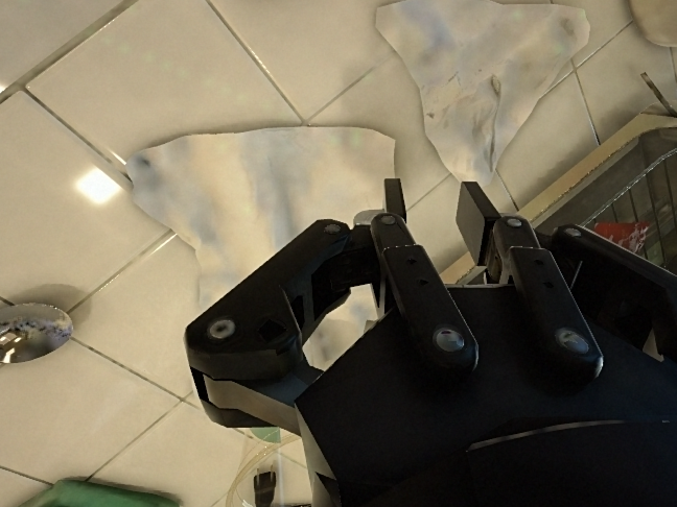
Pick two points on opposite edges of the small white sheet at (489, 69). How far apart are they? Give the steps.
True size ≈ 14.4 cm
Edge pixels: (422, 101), (589, 22)
Apparent size = √((589 − 422)² + (101 − 22)²) = 185 px
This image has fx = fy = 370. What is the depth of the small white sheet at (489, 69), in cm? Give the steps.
Distance from the camera = focal length × true size / apparent size = 370 × 14.4 / 185 = 28.8 cm
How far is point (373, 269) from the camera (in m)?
0.12
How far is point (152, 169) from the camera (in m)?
0.24
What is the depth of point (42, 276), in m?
0.24
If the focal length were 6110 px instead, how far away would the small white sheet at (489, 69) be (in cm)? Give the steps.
Distance from the camera = focal length × true size / apparent size = 6110 × 14.4 / 185 = 475.6 cm
